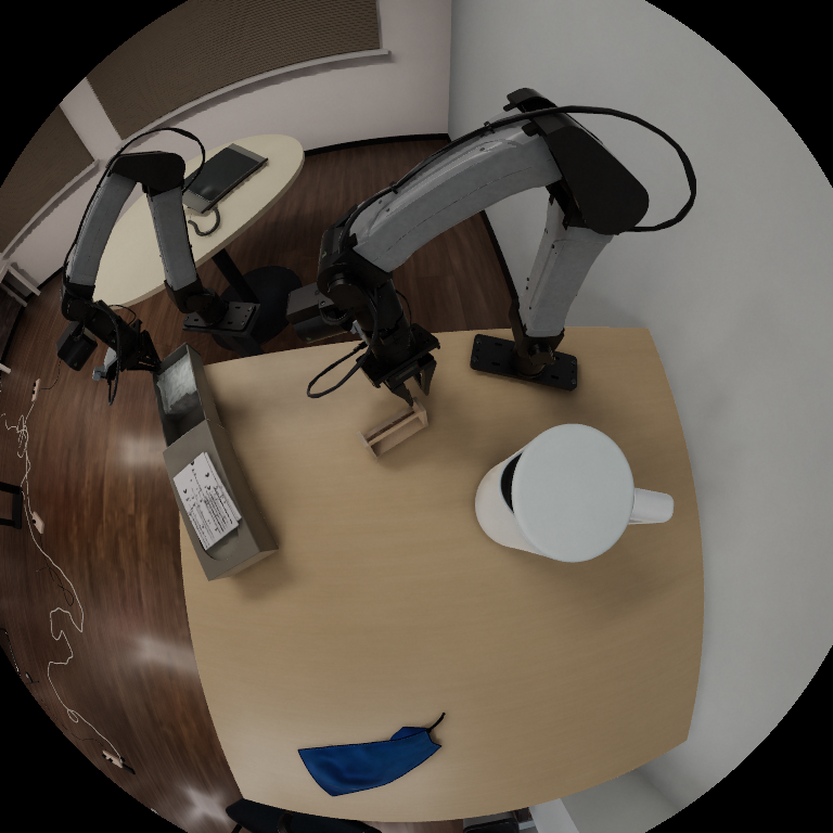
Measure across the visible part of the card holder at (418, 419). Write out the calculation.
Actual size ≈ 10.3 cm
Edges: (364, 446), (424, 408)
Size in pixels = √((424 − 364)² + (446 − 408)²) = 71 px
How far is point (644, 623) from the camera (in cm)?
41.0
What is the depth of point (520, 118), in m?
0.153
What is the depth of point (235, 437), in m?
0.540
